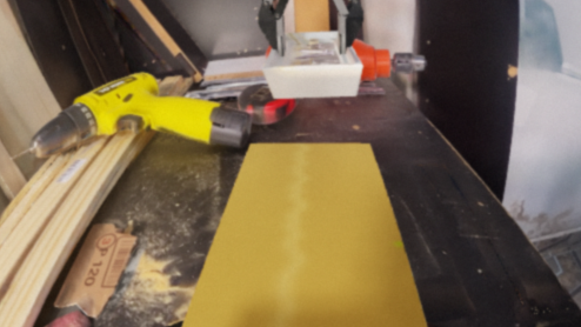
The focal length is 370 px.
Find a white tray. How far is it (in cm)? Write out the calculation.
Position in the image: (279, 79)
Opposite edges: (263, 66), (360, 62)
Size in the image = sqrt((360 - 263)^2 + (66 - 62)^2) = 97 px
Real size ≈ 7.7 cm
Depth = focal length * real size / size in the image = 370 * 7.7 / 97 = 29.4 cm
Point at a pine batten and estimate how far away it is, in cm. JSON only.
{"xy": [6, 260], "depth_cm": 19.2}
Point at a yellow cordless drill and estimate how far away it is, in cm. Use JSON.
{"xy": [119, 113], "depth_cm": 34.9}
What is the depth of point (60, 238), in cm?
22.5
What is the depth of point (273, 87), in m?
0.286
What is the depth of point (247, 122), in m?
0.386
